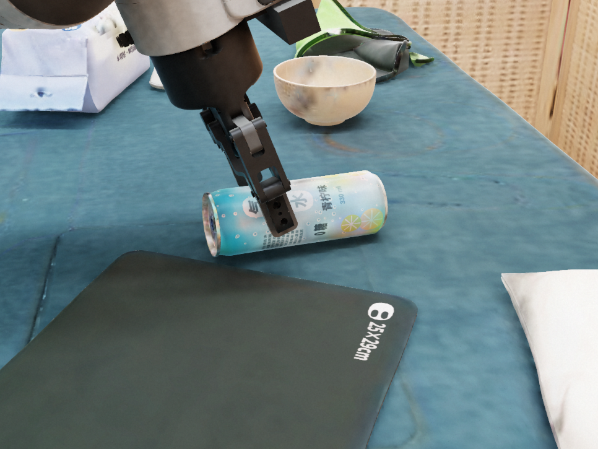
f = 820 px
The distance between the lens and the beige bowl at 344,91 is 35.4 in.
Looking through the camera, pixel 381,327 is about 23.2 in away.
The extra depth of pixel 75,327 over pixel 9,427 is 3.6 in.
